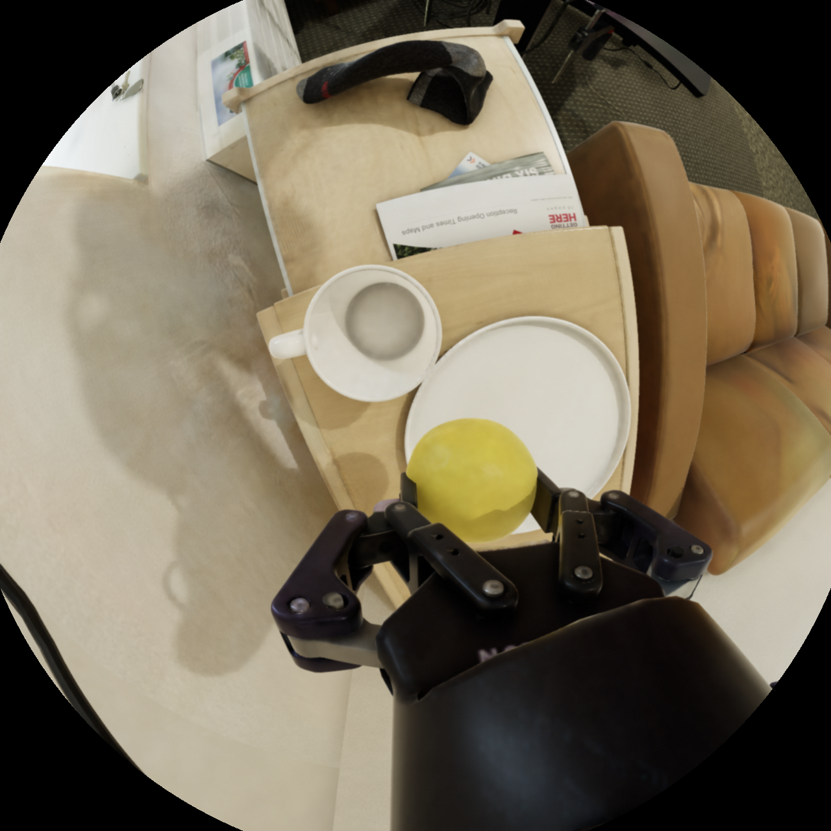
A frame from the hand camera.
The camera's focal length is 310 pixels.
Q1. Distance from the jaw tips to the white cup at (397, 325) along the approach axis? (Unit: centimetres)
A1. Roughly 13.8 centimetres.

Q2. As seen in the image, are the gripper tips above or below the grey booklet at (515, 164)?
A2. In the image, the gripper tips are below the grey booklet at (515, 164).

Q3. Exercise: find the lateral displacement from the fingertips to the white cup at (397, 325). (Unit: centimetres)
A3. That's 4.5 centimetres left.

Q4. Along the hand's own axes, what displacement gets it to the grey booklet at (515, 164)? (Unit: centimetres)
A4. The move is 7.9 centimetres right, 28.1 centimetres up and 13.9 centimetres forward.

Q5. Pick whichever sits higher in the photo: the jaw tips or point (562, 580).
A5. In the photo, the jaw tips appear higher than point (562, 580).

